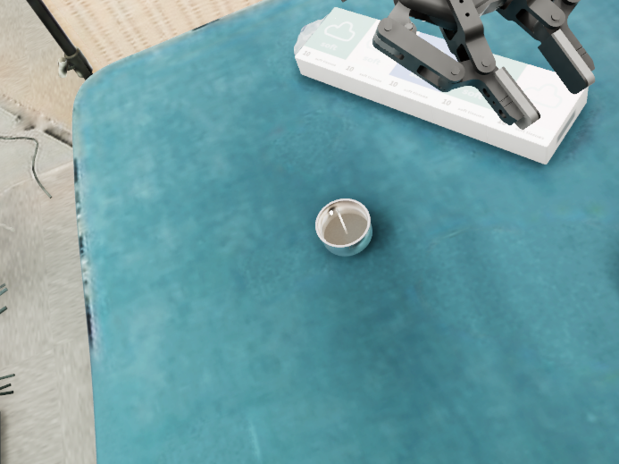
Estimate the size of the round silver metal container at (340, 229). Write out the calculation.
Actual size ≈ 5.3 cm
Opposite edges: (337, 200), (351, 255)
Size in pixels = sqrt((351 - 337)^2 + (255 - 200)^2) = 57 px
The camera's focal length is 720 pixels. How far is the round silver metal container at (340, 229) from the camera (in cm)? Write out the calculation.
Depth = focal length * actual size / size in pixels = 720 * 5.3 / 57 = 66.9 cm
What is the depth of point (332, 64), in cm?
74.7
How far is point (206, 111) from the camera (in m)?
0.81
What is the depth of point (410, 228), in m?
0.65
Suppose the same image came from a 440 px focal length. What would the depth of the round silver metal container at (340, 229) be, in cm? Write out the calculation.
Depth = focal length * actual size / size in pixels = 440 * 5.3 / 57 = 40.9 cm
